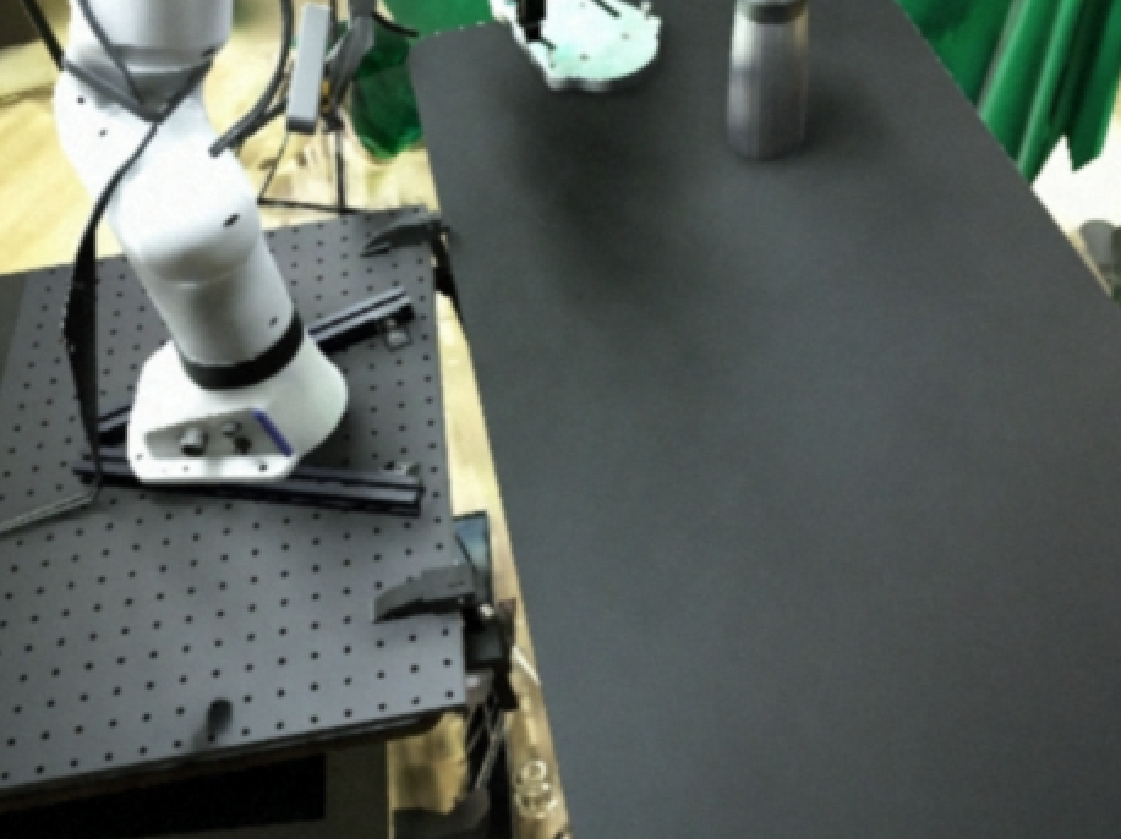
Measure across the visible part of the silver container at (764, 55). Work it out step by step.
Actual size ≈ 9.0 cm
Edges: (729, 77), (807, 77)
Size in the image = 807 - 729 = 78 px
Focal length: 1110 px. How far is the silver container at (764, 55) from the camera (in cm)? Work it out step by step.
Distance = focal length · actual size / size in the image = 1110 · 9.0 / 78 = 128.1 cm
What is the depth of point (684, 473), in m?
1.106
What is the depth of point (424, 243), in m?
1.338
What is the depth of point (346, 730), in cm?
97.7
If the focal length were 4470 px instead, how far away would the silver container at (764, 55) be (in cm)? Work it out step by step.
Distance = focal length · actual size / size in the image = 4470 · 9.0 / 78 = 515.8 cm
